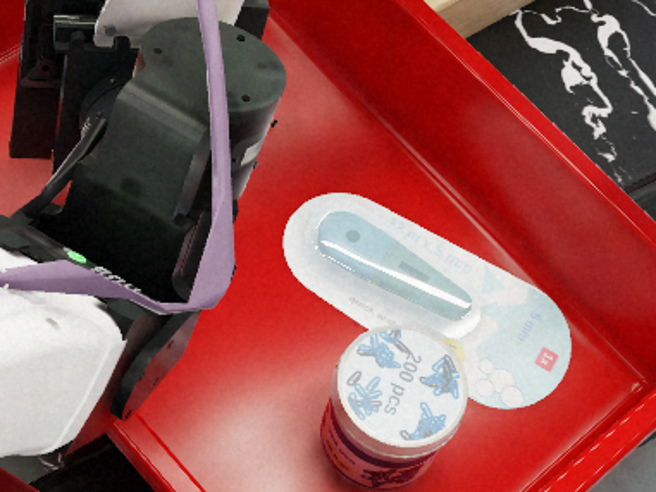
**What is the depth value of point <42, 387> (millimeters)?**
472 mm

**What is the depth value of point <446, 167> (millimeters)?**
842 mm

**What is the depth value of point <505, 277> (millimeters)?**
819 mm

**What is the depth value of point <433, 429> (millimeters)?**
691 mm

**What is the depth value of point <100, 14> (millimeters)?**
625 mm

